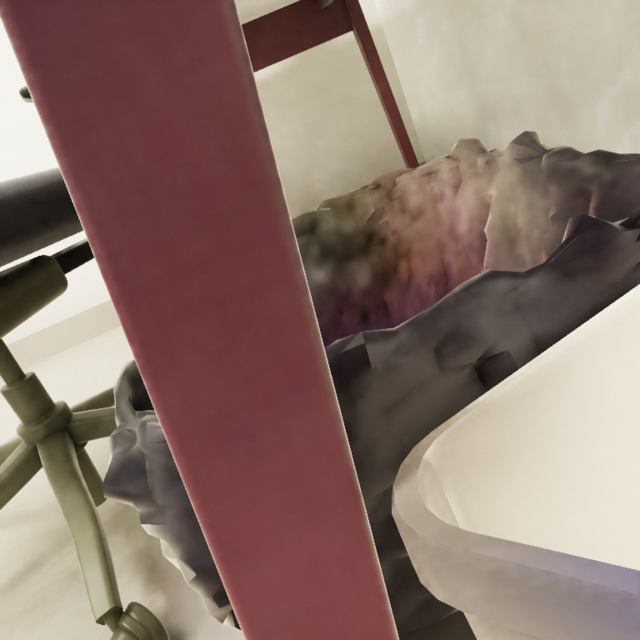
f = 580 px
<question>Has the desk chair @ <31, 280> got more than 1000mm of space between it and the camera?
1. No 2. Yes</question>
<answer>1</answer>
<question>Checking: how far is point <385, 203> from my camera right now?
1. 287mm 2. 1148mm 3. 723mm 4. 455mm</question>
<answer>4</answer>
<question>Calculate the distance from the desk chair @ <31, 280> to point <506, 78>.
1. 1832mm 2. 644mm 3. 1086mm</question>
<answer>3</answer>
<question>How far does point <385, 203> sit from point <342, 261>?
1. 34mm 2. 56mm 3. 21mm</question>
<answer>2</answer>
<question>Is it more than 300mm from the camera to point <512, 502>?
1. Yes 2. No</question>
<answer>2</answer>
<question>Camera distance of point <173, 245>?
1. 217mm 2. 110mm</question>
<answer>2</answer>
